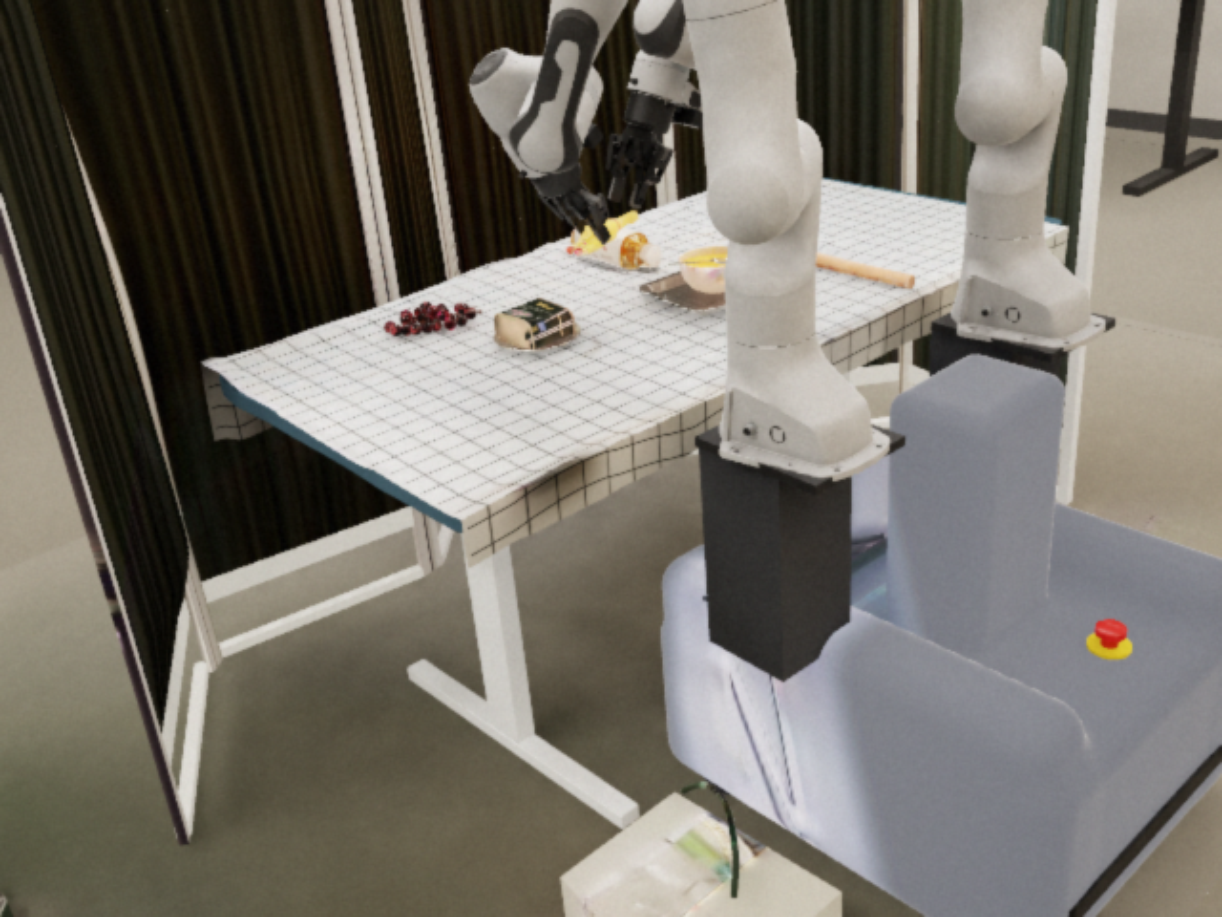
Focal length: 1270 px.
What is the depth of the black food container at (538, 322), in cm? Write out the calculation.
Actual size: about 12.2 cm
Edges: (498, 338), (570, 310)
Size in the image = sqrt((570 - 498)^2 + (338 - 310)^2) = 77 px
Depth = focal length * actual size / size in the image = 1270 * 12.2 / 77 = 201.2 cm
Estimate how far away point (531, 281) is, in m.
2.252
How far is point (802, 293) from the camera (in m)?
1.511
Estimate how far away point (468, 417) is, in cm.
176.9
